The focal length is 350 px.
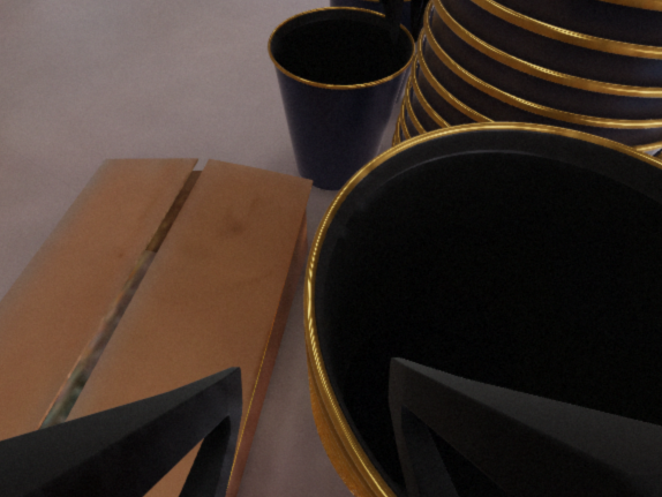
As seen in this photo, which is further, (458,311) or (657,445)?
(458,311)

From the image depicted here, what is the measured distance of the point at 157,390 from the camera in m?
0.369

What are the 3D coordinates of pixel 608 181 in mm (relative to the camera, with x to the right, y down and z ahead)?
(176, -42, 237)

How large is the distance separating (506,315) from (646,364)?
0.118 meters

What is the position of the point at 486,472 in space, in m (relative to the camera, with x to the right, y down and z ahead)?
(0.021, 0.031, 0.049)

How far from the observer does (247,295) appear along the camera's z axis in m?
0.445

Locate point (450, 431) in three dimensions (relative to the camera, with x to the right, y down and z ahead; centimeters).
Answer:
(2.0, 3.1, 6.0)

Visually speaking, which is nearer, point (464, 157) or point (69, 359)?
point (464, 157)

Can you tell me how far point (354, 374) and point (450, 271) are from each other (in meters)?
0.160

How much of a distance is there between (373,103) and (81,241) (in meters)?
0.489

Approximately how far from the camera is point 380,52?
0.700m

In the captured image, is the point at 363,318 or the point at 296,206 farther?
the point at 296,206

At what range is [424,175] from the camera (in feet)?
0.812

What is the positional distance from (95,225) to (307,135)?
0.378m

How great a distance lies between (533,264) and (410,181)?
14.5 centimetres

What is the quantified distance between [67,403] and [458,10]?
52.5 centimetres

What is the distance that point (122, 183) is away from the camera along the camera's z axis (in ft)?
1.799

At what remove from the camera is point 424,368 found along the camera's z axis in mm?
81

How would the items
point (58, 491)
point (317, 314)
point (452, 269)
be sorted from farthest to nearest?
1. point (452, 269)
2. point (317, 314)
3. point (58, 491)

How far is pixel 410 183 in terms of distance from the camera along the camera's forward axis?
0.246m

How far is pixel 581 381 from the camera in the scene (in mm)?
295

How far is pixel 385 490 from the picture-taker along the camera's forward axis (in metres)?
0.122

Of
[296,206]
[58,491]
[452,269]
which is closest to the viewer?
[58,491]
